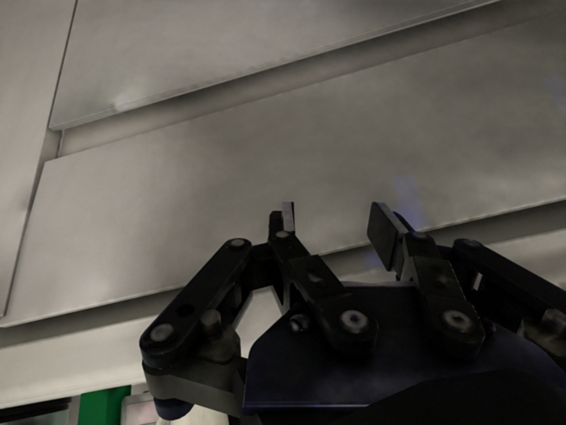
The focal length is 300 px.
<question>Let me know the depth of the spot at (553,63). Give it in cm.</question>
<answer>24.4 centimeters</answer>
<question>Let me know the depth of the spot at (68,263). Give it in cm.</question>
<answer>25.9 centimeters</answer>
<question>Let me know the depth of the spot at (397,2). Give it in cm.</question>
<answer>30.5 centimeters</answer>
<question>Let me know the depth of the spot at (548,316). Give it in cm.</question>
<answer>8.7 centimeters</answer>
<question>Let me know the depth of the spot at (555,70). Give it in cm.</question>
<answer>24.1 centimeters</answer>
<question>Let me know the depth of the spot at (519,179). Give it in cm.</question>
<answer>21.2 centimeters</answer>
